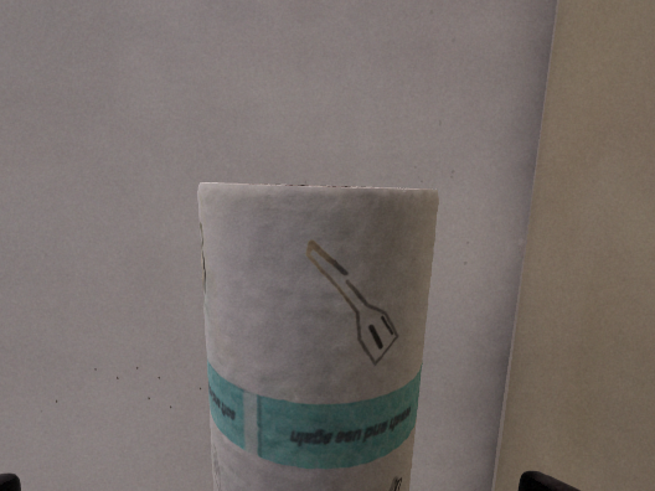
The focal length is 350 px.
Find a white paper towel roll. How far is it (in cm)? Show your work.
Location: (325, 481)
Opposite edges: (207, 374), (420, 374)
Apparent size = 420 - 207 = 213 px
True size ≈ 7.0 cm
Distance = focal length * true size / apparent size = 350 * 7.0 / 213 = 11.5 cm
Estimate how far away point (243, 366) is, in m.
0.105
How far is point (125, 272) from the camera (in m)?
0.393
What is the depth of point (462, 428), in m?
0.434
